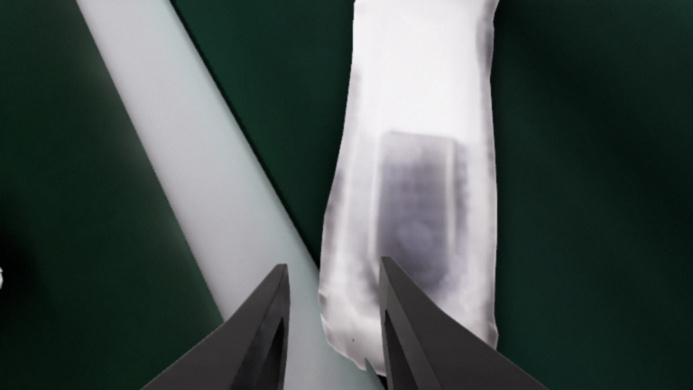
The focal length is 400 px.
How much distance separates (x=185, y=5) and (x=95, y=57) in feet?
0.19

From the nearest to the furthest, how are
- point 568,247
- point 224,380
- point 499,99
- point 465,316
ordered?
1. point 224,380
2. point 465,316
3. point 568,247
4. point 499,99

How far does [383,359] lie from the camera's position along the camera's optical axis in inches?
6.13

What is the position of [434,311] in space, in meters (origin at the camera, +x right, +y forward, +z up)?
(0.017, 0.078, -0.023)

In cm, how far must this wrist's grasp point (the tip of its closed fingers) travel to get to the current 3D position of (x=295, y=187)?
8.2

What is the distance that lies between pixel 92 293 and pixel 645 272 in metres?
0.24

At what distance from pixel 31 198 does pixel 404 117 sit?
0.17 meters

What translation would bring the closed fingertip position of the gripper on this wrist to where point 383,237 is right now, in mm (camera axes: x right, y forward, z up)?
(19, 45, 7)

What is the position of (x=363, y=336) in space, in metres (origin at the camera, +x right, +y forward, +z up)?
(0.007, 0.157, -0.056)

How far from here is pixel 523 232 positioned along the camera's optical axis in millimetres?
185

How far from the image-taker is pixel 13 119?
188mm

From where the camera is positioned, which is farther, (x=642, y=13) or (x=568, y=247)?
(x=642, y=13)

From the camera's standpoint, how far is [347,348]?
15.5 centimetres

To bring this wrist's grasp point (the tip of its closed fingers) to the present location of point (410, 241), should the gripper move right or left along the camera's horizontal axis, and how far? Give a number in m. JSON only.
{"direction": "right", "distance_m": 0.029}

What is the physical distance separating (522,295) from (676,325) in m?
0.07

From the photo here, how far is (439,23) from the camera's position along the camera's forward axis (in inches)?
7.70

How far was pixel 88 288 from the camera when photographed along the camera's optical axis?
163 millimetres

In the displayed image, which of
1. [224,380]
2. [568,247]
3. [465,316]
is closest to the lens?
[224,380]

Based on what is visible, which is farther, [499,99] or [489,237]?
[499,99]

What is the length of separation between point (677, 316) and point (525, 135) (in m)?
0.10

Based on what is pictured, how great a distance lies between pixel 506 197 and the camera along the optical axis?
0.624 ft

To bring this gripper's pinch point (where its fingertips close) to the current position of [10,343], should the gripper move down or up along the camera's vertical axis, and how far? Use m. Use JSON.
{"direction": "down", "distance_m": 0.034}

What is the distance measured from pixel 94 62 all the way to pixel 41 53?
0.03 meters

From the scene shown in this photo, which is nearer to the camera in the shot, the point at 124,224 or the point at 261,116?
the point at 124,224

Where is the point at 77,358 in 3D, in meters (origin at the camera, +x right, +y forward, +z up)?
(-0.105, 0.155, -0.064)

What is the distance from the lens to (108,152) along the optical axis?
0.600 ft

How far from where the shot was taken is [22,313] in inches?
6.29
